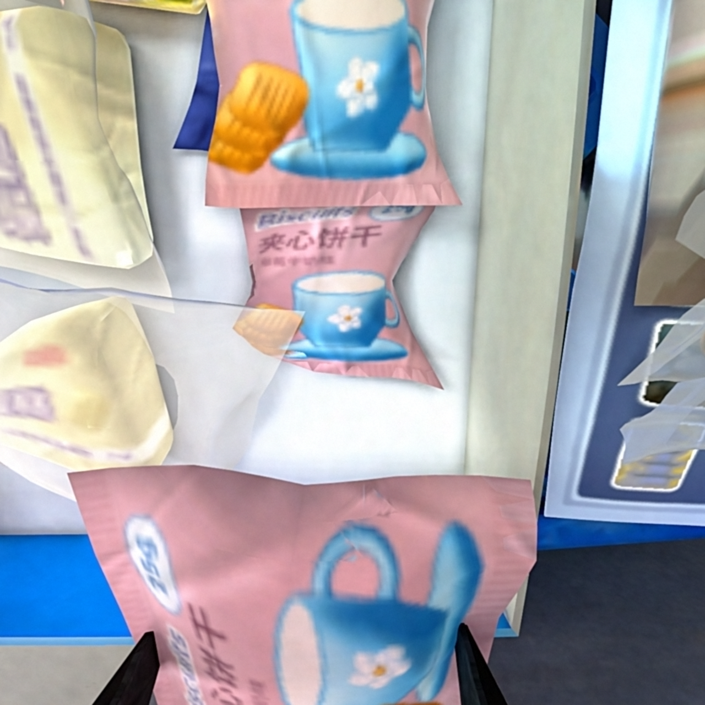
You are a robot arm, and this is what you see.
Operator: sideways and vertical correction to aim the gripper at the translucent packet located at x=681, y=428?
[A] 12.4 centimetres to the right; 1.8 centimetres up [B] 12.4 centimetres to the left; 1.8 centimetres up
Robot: [A] 12.4 centimetres to the right; 1.8 centimetres up
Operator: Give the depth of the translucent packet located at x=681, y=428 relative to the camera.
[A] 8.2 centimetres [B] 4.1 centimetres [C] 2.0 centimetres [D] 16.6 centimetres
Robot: [D] 16.6 centimetres
